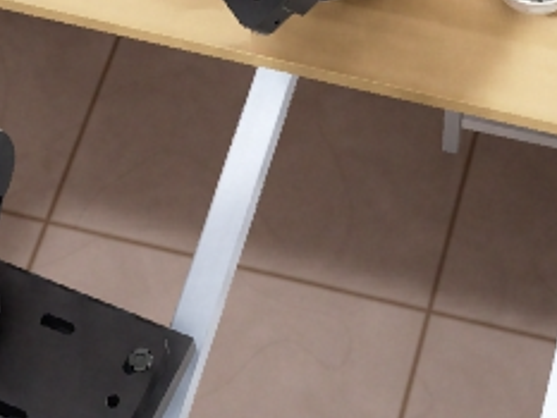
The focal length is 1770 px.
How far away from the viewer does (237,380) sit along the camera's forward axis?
1.70m

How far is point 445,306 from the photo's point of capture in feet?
5.65

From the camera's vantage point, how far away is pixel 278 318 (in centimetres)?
172.6

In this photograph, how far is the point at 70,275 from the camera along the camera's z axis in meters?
1.76

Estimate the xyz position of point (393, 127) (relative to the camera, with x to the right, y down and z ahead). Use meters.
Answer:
(0.118, -0.084, 1.821)

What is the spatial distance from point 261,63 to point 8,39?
1.16 metres

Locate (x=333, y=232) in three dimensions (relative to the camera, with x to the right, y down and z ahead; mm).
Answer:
(55, 24, 1767)

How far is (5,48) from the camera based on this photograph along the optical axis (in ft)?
6.20

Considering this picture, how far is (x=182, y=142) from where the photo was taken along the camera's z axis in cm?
182.5

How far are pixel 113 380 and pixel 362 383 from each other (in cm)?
101.4

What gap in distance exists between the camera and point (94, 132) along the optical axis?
1.84 metres

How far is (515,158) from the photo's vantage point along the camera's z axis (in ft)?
5.89

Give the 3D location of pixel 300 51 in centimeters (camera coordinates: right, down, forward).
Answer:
(0.9, -7.0, 77.7)

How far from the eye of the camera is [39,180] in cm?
181.2

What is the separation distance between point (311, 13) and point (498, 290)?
978mm
